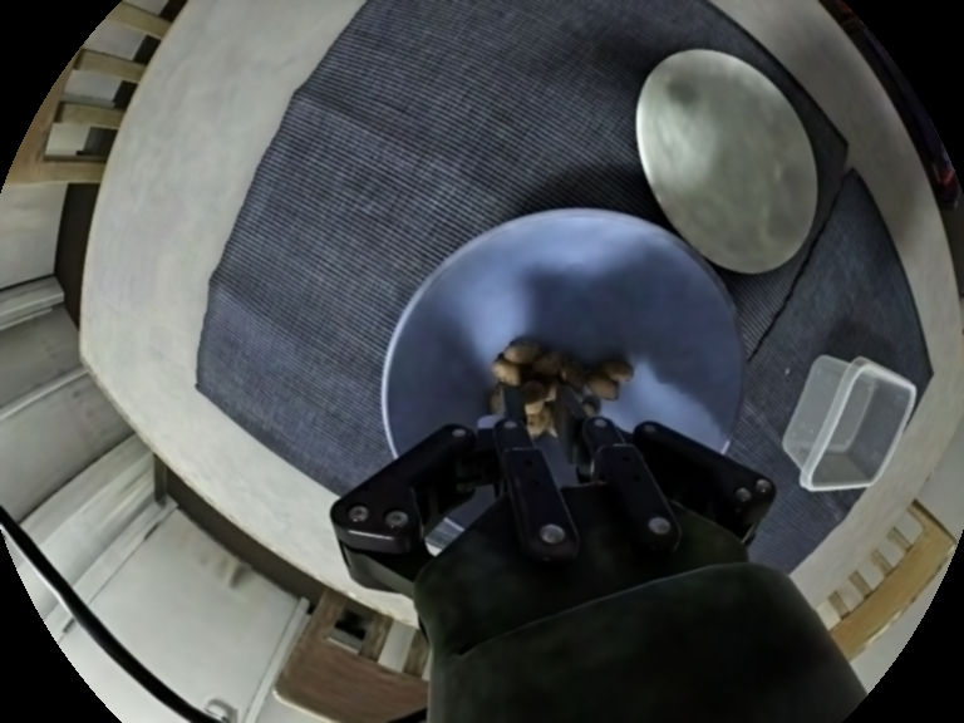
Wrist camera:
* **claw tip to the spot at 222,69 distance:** 31.7 cm.
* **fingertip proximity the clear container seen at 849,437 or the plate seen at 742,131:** The plate.
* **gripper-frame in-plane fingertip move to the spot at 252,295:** 17.3 cm left, then 5.2 cm up.
